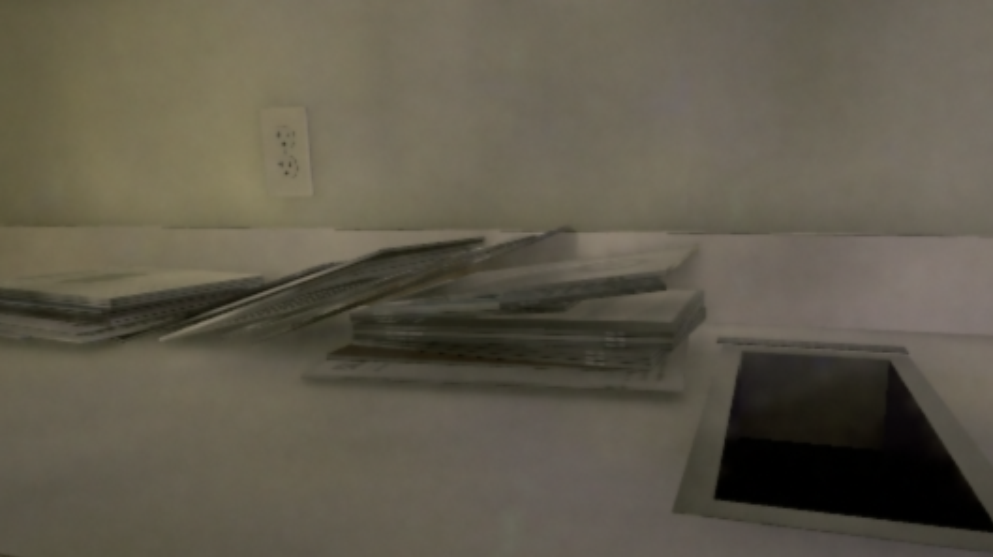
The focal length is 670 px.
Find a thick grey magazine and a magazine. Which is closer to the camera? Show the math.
Thick grey magazine: pixel (498, 351), depth ≈ 56.9 cm
Magazine: pixel (579, 270), depth ≈ 63.5 cm
Compare the depths: 56.9 < 63.5
Closer: thick grey magazine
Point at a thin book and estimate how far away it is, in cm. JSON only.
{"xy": [119, 291], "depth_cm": 73.0}
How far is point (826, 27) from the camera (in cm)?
70.0
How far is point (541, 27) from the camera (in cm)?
78.4
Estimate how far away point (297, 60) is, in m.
0.882
